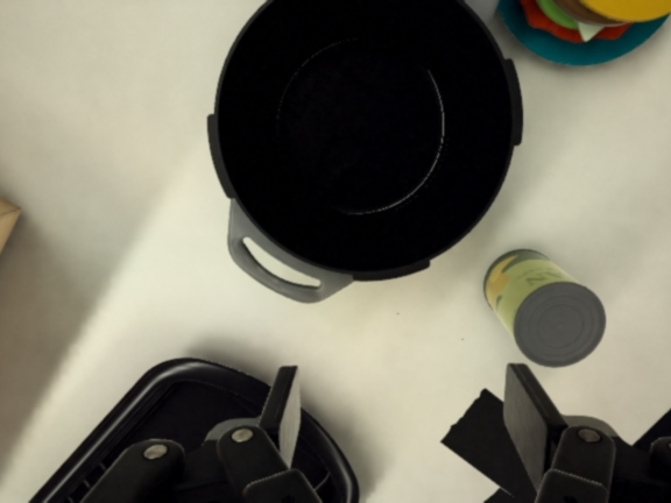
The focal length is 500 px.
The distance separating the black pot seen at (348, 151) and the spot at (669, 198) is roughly 0.184 metres.
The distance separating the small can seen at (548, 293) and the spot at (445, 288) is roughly 0.074 metres.
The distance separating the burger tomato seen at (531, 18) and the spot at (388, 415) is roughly 0.240 metres.
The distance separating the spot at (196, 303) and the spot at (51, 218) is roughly 0.092 metres.
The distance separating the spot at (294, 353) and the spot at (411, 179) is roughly 0.127 metres.
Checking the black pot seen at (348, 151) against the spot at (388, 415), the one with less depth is the black pot seen at (348, 151).
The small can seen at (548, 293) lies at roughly 0.228 metres from the camera.
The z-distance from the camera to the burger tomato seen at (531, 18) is 0.236 metres.
